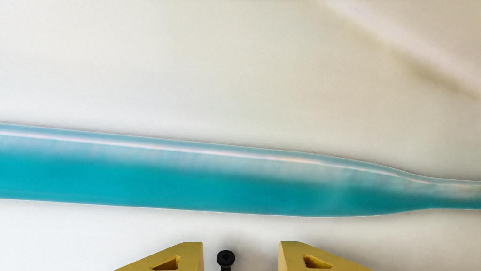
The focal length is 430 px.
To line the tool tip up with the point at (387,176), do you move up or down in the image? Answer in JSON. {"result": "up"}
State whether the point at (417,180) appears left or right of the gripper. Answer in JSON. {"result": "right"}
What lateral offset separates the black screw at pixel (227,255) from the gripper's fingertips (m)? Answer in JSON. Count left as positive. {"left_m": 0.003}
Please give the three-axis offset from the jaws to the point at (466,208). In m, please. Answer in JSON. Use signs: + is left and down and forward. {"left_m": -0.052, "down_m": -0.006, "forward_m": 0.008}
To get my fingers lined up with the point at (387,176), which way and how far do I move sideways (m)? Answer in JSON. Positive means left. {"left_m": -0.032}
